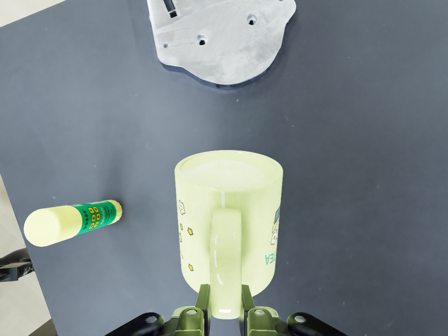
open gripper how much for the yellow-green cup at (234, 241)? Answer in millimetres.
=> About 76 mm.
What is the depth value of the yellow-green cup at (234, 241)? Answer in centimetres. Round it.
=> Estimated at 13 cm.
